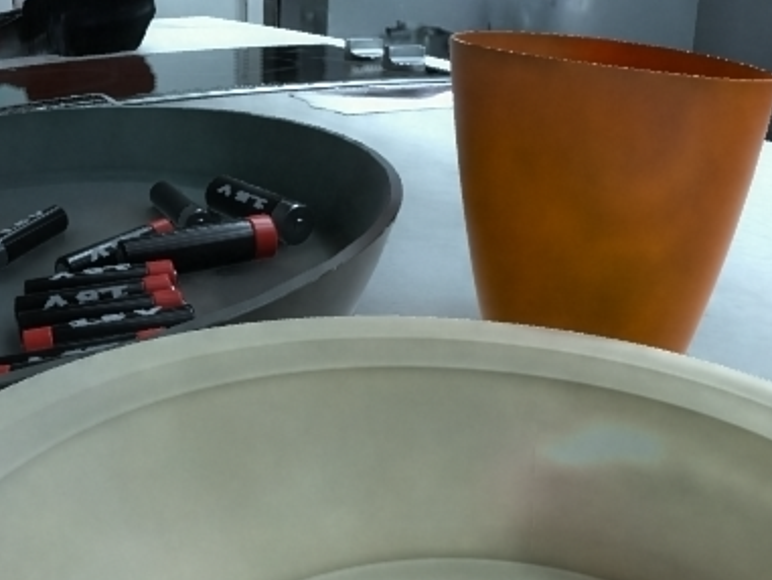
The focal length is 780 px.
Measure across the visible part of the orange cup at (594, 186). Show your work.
Real span ≈ 6.3 cm
Edges: (458, 163), (741, 212)
Span in pixels = √((741 - 458)² + (212 - 163)²) = 287 px
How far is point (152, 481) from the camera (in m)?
0.101
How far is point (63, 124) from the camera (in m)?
0.305
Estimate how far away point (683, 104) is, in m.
0.140
